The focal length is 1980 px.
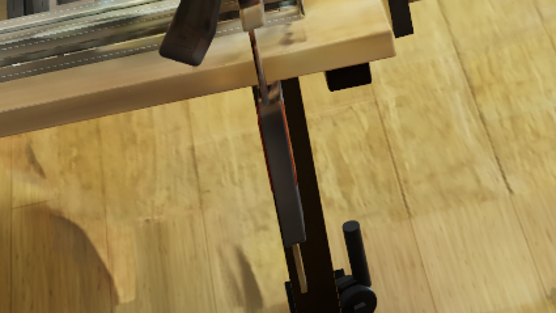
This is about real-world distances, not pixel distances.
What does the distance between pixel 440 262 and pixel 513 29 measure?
21.63 inches

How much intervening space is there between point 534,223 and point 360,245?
27.5 cm

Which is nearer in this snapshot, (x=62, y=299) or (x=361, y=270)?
(x=361, y=270)

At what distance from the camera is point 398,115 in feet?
9.311

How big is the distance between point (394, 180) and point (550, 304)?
35.5 cm

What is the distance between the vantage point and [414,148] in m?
2.765

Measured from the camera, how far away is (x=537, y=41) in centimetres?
292.9

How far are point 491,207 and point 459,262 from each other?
117 millimetres

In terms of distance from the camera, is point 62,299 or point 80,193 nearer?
point 62,299

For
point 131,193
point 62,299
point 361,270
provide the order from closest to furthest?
point 361,270, point 62,299, point 131,193

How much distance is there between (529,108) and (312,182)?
869mm

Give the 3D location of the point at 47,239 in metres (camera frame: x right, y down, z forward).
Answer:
(-0.320, 0.115, 2.752)

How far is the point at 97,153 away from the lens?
2.904 meters

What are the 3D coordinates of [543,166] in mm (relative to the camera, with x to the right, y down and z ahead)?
(357, 14, 2674)

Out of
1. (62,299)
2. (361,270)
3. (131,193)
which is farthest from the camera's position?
(131,193)

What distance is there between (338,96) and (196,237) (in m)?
0.356

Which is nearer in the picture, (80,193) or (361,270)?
(361,270)

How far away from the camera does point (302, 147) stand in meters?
1.965

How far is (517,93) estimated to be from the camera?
282.8cm

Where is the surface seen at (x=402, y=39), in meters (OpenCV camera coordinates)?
(0.188, -0.176, 3.002)

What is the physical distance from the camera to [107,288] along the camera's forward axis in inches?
103.70

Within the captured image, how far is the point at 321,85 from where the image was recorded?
2.940m

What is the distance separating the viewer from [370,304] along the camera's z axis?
2470mm
